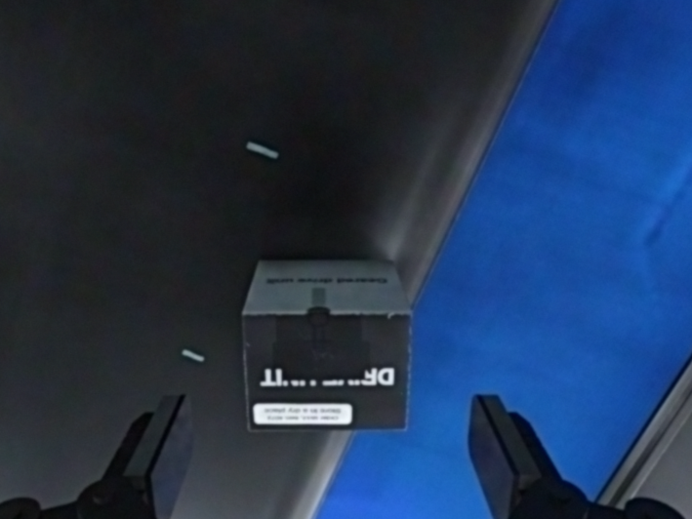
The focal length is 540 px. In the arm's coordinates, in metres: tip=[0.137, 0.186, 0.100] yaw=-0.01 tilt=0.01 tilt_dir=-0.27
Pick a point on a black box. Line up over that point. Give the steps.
Black box: pixel (356, 377)
Where the gripper would land: (329, 378)
Error right in the picture ≈ 0.010 m
Error up in the picture ≈ 0.001 m
Picture right, in the arm's axes = (cos(yaw), sin(yaw)) = (cos(-0.01), sin(-0.01)) = (1.000, -0.010)
Picture up, in the arm's axes = (-sin(yaw), cos(yaw)) = (0.010, 1.000)
Move = error right × picture right + error up × picture up = 0.010 × (1.000, -0.010) + 0.001 × (0.010, 1.000) = (0.010, 0.001) m
New position = tip + move = (0.137, 0.186) + (0.010, 0.001) = (0.147, 0.187) m
Distance to move = √(0.010² + 0.001²) = 0.010 m
Lined up before moving (within 0.02 m)? 0.010 < 0.02, so yes
